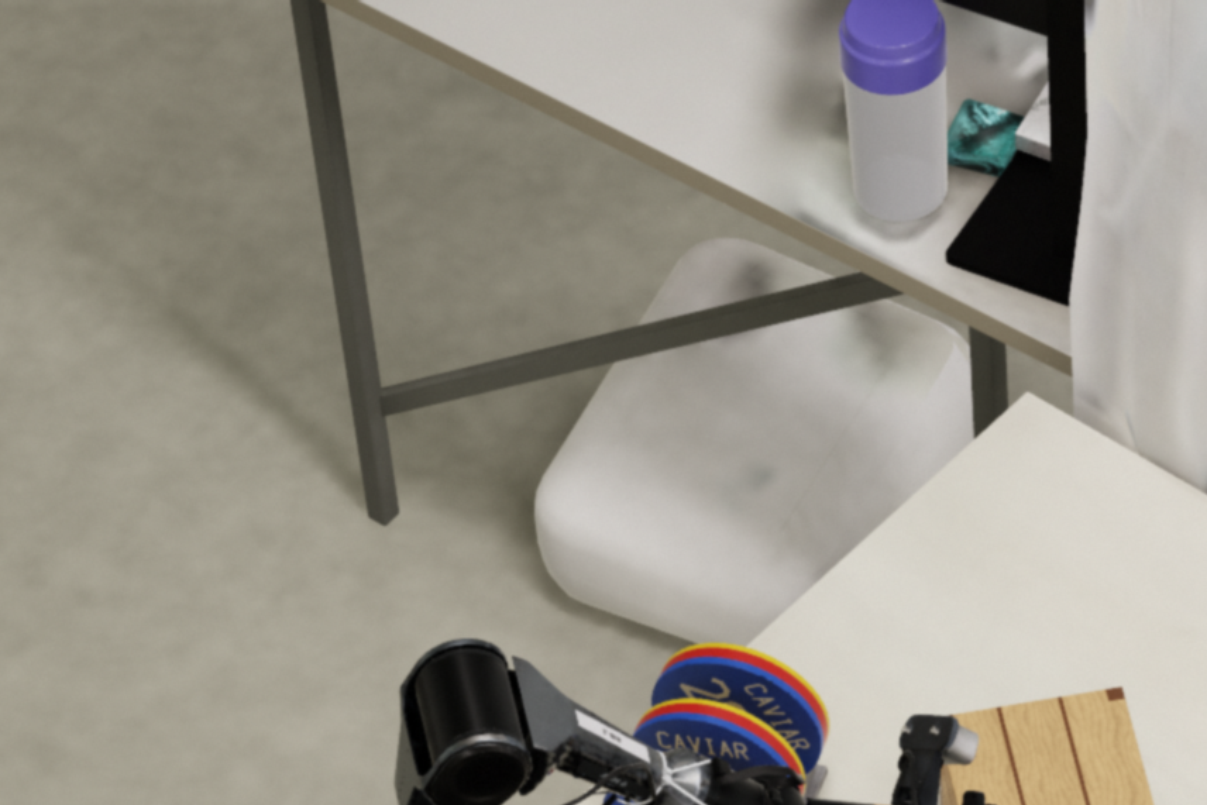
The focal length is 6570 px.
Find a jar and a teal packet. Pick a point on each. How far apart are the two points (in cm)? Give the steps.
Jar: pixel (887, 157), depth ≈ 503.0 cm
Teal packet: pixel (986, 136), depth ≈ 511.4 cm
Offset across the image ≈ 8.4 cm
Depth offset = 511.4 − 503.0 = 8.4 cm
Total distance = √(offset across the image² + depth offset²) = √(8.4² + 8.4²) = 11.9 cm
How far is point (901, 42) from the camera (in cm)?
494.6
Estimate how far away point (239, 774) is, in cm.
576.7
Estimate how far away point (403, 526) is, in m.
5.940
